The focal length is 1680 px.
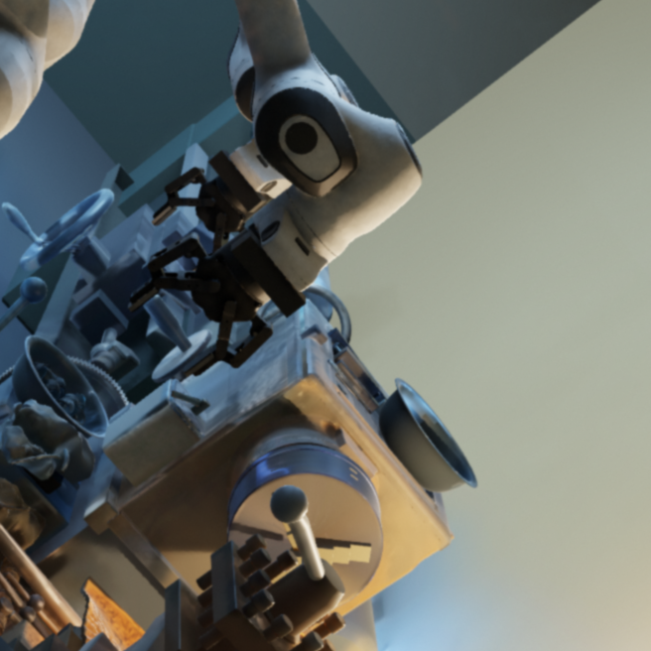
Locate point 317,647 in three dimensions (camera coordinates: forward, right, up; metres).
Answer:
(1.689, -0.008, -0.324)

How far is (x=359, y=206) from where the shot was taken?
67.11 inches

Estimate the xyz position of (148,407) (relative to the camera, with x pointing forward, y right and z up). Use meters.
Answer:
(2.436, -0.257, -0.119)

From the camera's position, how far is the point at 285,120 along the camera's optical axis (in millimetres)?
1666

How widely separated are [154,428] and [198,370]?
2.091ft

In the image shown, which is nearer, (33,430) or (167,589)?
(167,589)

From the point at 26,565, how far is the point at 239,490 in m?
0.361

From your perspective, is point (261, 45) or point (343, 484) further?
point (343, 484)

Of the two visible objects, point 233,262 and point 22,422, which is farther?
point 22,422

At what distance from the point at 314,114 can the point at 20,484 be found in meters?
1.029

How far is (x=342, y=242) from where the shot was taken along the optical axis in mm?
1731

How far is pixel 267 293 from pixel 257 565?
0.283 m

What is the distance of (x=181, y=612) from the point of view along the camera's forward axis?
1737mm

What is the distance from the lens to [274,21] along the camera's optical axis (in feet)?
5.748

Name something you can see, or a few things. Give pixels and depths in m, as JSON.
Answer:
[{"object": "lathe tool post", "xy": [214, 646], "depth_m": 1.703}, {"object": "large metal bowl", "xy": [429, 458], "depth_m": 2.456}, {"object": "tool post lever", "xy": [293, 499], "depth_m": 1.557}, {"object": "metal rod", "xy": [46, 587], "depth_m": 2.412}, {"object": "crumpled rag", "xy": [34, 424], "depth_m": 2.459}, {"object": "metal box", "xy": [175, 422], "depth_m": 2.409}]

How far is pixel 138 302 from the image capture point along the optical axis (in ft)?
5.776

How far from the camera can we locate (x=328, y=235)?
171.6 cm

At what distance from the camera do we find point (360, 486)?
223.7 cm
